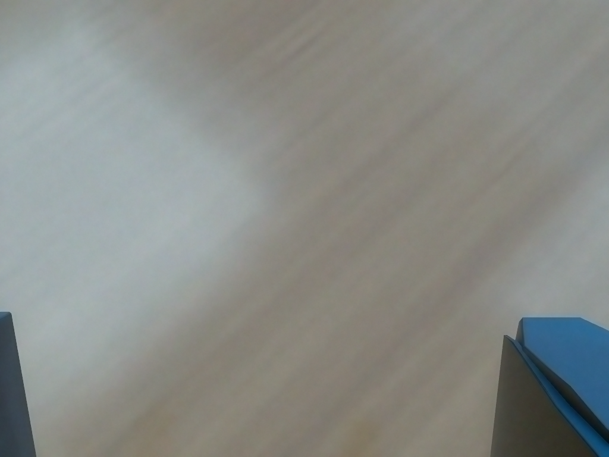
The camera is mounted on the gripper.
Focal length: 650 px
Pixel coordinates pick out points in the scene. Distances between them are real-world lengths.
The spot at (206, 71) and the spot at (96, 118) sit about 0.029m from each other.
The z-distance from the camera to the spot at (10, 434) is 0.070m.
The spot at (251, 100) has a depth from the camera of 0.156m.
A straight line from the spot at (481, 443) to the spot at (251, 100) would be 0.093m long.
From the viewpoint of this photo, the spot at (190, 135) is 0.152m away.
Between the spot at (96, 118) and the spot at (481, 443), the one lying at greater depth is the spot at (96, 118).
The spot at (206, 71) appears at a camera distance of 0.158m.
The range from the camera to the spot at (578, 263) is 0.147m.
